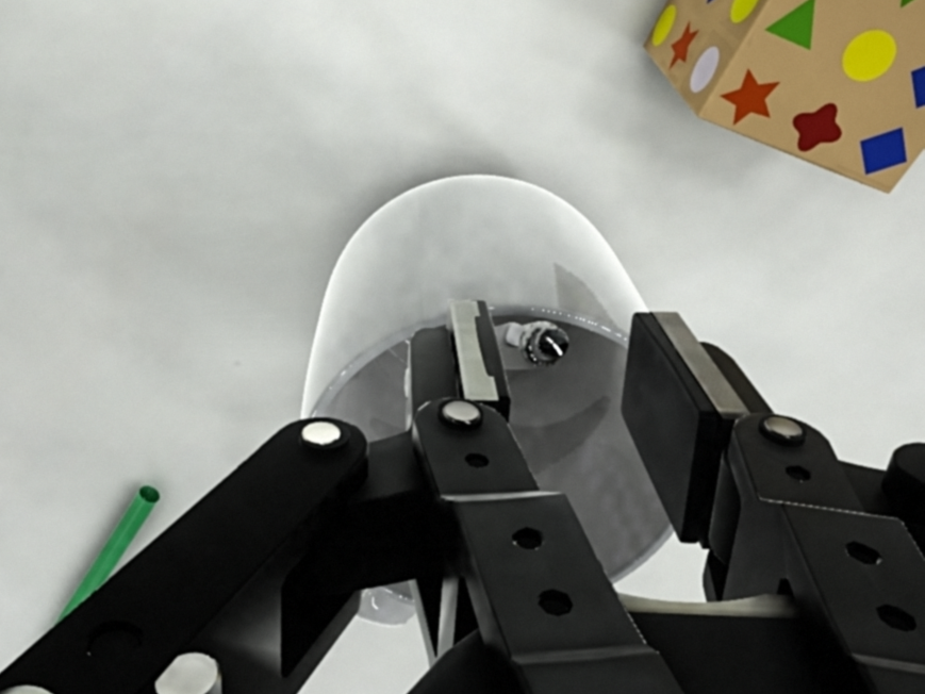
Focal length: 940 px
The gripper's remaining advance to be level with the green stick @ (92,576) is 5 inches.
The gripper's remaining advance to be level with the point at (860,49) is 2 inches.
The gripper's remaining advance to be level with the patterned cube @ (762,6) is 2 inches.
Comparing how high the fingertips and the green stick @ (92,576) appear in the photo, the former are higher.
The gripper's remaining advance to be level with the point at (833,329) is 5 inches.
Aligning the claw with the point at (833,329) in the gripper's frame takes 5 inches to the right and 2 inches down.
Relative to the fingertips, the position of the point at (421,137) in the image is higher.
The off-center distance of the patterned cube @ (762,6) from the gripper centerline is 2 inches to the right.
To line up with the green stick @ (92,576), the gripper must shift left.
